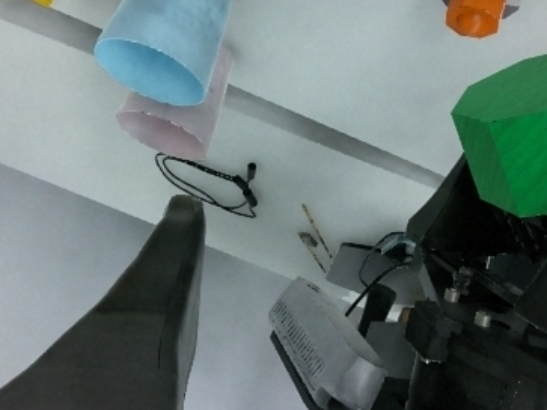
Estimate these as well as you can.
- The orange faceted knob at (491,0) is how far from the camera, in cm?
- Roughly 36.5 cm.
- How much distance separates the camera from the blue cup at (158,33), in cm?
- Roughly 40.6 cm.
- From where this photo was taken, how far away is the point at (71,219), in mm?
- Roughly 1349 mm.
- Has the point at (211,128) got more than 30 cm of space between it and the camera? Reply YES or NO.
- YES.
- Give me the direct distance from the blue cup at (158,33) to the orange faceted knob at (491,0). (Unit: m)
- Roughly 0.180 m.
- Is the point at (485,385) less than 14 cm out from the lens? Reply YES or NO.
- NO.
